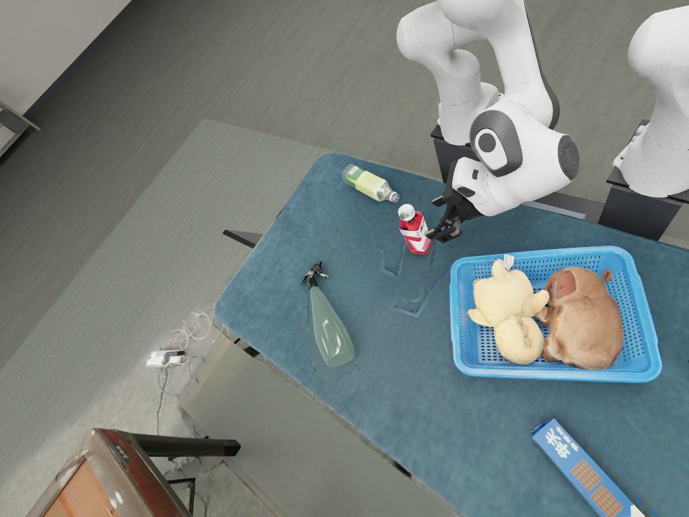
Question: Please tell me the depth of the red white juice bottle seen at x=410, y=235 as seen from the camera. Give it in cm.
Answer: roughly 92.8cm

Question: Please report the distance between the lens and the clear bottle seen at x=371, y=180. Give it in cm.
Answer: roughly 112.4cm

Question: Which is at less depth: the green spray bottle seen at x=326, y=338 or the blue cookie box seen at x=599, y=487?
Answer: the blue cookie box

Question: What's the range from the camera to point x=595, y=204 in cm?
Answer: roughly 156.3cm

